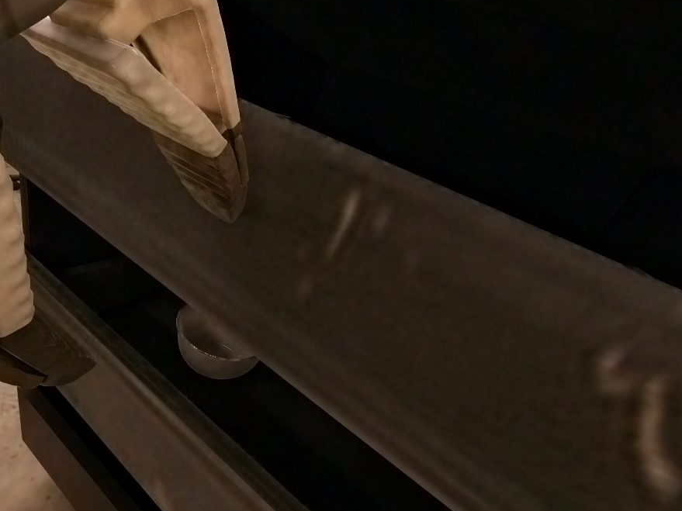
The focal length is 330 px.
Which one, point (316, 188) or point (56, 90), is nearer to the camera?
point (316, 188)

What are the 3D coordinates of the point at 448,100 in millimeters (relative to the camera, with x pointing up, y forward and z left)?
(266, 626, -169)

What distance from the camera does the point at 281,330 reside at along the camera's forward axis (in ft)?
0.592

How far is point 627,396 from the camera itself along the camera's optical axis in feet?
0.428

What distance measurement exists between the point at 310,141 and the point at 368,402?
133 millimetres

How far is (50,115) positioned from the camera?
220 mm

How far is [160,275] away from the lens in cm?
21.0

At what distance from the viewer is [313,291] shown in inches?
6.59

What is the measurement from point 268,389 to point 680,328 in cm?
40.5

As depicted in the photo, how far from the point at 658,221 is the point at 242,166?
1.762ft

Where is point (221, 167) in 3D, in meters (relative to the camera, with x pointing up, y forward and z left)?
(0.029, 0.105, 0.042)

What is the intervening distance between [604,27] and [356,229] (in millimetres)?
137

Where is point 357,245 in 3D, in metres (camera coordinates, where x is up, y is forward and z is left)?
(0.004, 0.154, -0.004)

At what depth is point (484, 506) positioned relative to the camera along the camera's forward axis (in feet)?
0.519

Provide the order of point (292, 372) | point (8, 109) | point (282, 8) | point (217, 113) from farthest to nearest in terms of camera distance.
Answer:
point (282, 8), point (8, 109), point (292, 372), point (217, 113)

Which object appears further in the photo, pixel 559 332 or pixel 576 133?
pixel 576 133

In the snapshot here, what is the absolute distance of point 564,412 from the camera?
5.45 inches

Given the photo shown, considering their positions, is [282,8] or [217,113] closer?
[217,113]

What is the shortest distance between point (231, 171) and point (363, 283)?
7.9 centimetres

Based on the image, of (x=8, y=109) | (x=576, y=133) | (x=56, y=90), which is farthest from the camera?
(x=576, y=133)

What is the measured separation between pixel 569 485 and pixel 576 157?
23.02 inches

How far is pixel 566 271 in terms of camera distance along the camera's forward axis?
0.129 metres

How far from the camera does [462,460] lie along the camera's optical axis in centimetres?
15.7
